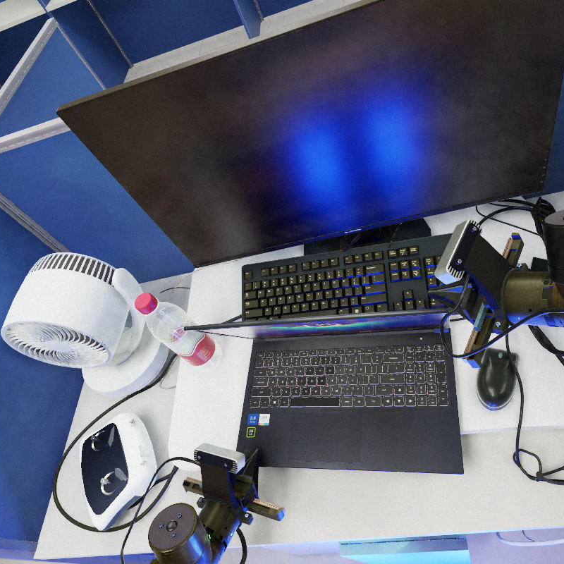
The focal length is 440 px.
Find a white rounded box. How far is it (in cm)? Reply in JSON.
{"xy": [111, 451], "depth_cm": 82.3}
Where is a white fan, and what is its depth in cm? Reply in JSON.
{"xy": [75, 304], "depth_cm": 77.4}
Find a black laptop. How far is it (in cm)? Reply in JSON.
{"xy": [301, 374], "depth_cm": 77.3}
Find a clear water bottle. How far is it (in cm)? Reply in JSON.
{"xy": [170, 320], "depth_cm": 72.8}
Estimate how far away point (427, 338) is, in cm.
73.7
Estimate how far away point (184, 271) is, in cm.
111.0
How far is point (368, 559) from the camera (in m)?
0.819
